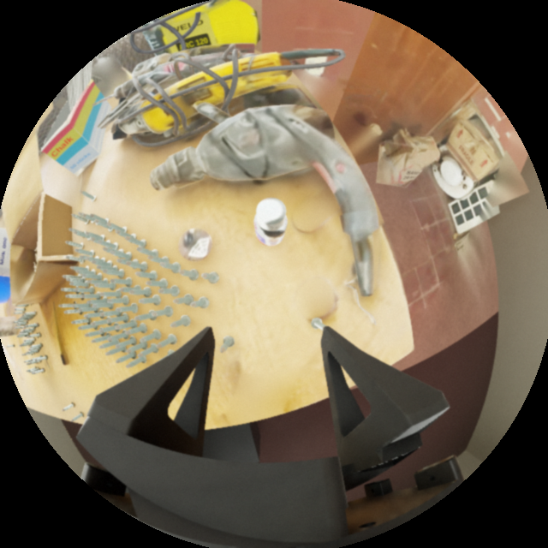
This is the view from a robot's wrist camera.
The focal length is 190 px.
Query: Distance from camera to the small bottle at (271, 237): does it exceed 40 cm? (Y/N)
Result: N
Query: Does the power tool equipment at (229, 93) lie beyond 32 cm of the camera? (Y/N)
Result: N
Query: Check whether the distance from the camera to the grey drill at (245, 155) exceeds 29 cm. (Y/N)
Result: N
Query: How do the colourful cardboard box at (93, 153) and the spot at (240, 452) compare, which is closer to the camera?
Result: colourful cardboard box at (93, 153)
